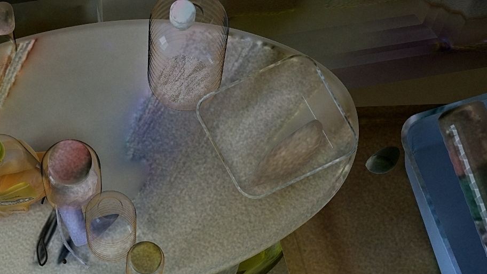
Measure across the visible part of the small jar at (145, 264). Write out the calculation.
Physical span ≈ 4.2 cm
Opposite edges: (126, 264), (163, 264)
Span in pixels = 163 - 126 = 37 px
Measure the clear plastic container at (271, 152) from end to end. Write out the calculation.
Physical span ≈ 14.8 cm
Opposite edges: (217, 153), (335, 98)
Span in pixels = sqrt((335 - 217)^2 + (153 - 98)^2) = 130 px
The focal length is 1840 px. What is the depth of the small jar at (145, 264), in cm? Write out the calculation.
Depth = focal length * physical span / span in pixels = 1840 * 4.2 / 37 = 208.9 cm
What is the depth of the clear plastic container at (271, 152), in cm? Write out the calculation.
Depth = focal length * physical span / span in pixels = 1840 * 14.8 / 130 = 209.5 cm
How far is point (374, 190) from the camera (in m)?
2.398
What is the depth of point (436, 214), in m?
2.176
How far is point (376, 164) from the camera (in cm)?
214.2
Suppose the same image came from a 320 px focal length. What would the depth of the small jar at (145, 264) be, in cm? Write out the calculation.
Depth = focal length * physical span / span in pixels = 320 * 4.2 / 37 = 36.3 cm
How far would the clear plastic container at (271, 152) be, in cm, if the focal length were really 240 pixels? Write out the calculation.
Depth = focal length * physical span / span in pixels = 240 * 14.8 / 130 = 27.3 cm
